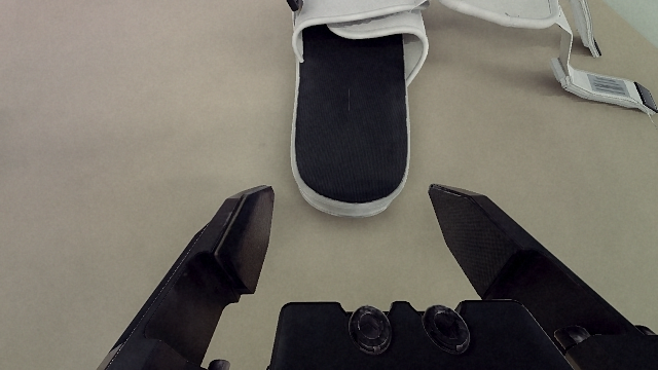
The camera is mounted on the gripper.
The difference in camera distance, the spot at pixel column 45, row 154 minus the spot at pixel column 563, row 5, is -0.05 m.
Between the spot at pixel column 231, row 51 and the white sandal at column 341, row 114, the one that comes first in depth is the white sandal at column 341, row 114.
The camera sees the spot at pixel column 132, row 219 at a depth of 0.14 m.
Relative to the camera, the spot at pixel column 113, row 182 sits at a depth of 0.15 m.
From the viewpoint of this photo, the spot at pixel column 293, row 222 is 0.14 m away.
